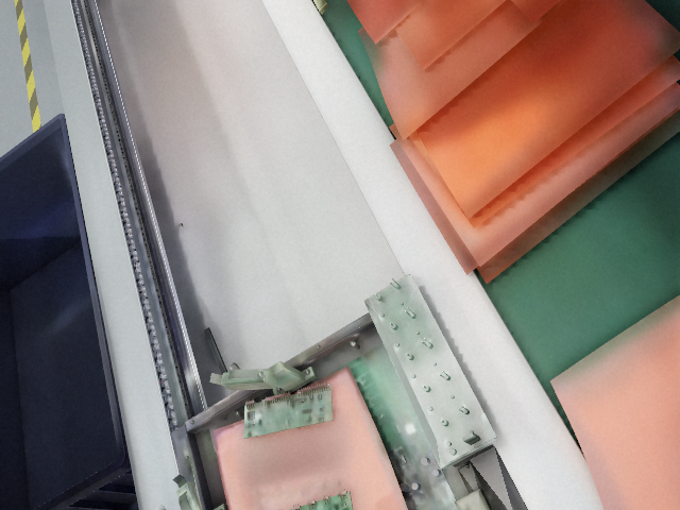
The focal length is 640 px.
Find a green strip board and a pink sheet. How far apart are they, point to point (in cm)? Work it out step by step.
Green strip board: pixel (469, 420), depth ≈ 51.8 cm
Pink sheet: pixel (355, 459), depth ≈ 56.6 cm
Offset across the image ≈ 10.3 cm
Depth offset = 56.6 - 51.8 = 4.8 cm
Straight-line distance = sqrt(offset across the image^2 + depth offset^2) = sqrt(10.3^2 + 4.8^2) = 11.4 cm
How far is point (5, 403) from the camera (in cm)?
108.2
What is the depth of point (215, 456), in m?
0.646
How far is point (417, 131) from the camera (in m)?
0.651
